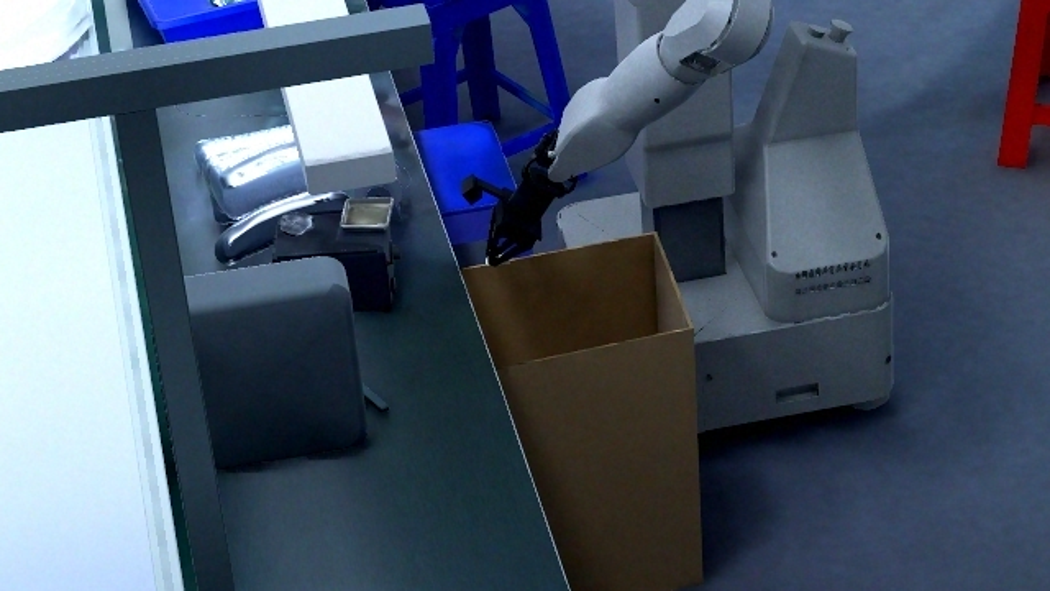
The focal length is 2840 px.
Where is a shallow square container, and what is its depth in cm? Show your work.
Location: (361, 217)
Opposite edges: (343, 214), (390, 214)
Size in pixels = 390 − 343 = 47 px
Actual size ≈ 6.7 cm
Depth = focal length × actual size / size in pixels = 2840 × 6.7 / 47 = 404.9 cm
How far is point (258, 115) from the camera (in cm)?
449.1
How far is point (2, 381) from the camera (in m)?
3.094
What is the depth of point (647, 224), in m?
4.914
